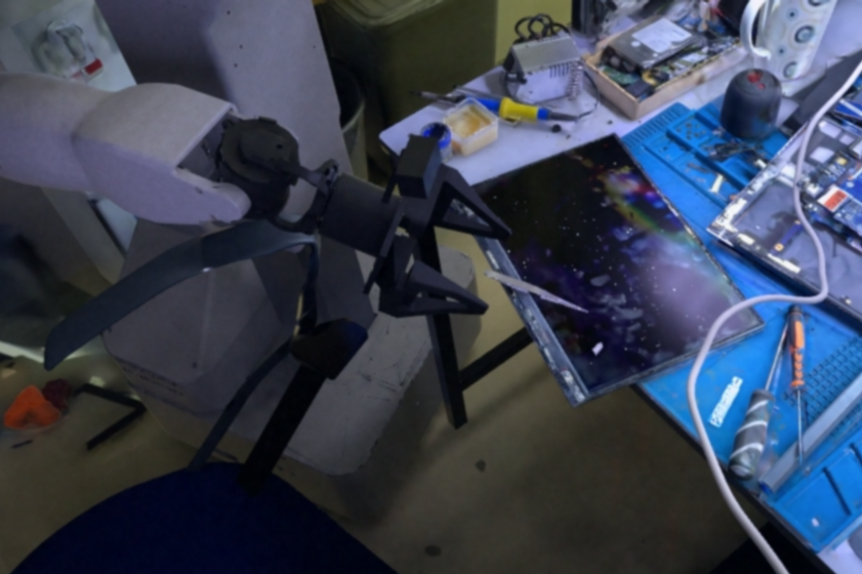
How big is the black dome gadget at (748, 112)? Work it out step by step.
Real span ≈ 8.2 cm
Endpoints: (742, 140), (760, 68)
Apparent span = sqrt((760 - 742)^2 + (140 - 68)^2) = 74 px
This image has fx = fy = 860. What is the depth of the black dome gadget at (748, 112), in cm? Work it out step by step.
Depth = focal length * real span / apparent span = 860 * 8.2 / 74 = 95.3 cm
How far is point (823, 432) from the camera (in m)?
0.780
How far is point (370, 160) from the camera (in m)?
2.147
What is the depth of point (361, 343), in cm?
113.9
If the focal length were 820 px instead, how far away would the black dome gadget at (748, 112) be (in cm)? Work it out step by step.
Depth = focal length * real span / apparent span = 820 * 8.2 / 74 = 90.9 cm
